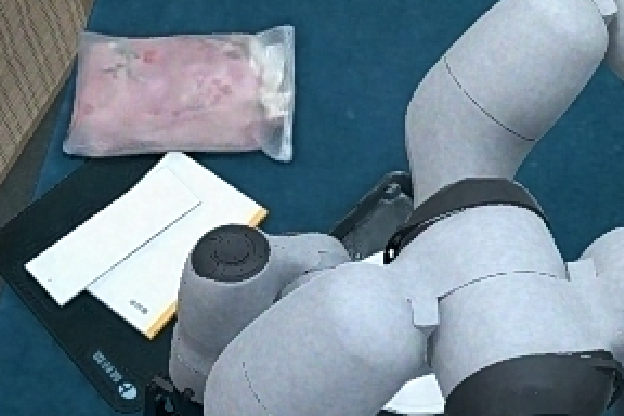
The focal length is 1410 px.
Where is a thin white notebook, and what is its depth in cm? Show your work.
Pixel: (152, 282)
Edges: (104, 305), (220, 179)
Apparent size = sqrt((220 - 104)^2 + (305 - 179)^2) = 171 px
Real size: about 21.1 cm
Depth = focal length * real size / apparent size = 1410 * 21.1 / 171 = 174.0 cm
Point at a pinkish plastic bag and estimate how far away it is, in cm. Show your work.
Pixel: (152, 76)
Edges: (75, 87), (294, 94)
Apparent size = sqrt((294 - 75)^2 + (94 - 87)^2) = 219 px
Real size: about 27.4 cm
Depth = focal length * real size / apparent size = 1410 * 27.4 / 219 = 176.4 cm
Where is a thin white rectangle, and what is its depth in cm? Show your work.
Pixel: (107, 250)
Edges: (43, 285), (183, 182)
Apparent size = sqrt((183 - 43)^2 + (285 - 182)^2) = 174 px
Real size: about 21.0 cm
Depth = focal length * real size / apparent size = 1410 * 21.0 / 174 = 170.2 cm
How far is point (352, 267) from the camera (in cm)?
98.3
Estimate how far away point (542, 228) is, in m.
1.007
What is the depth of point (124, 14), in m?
1.834
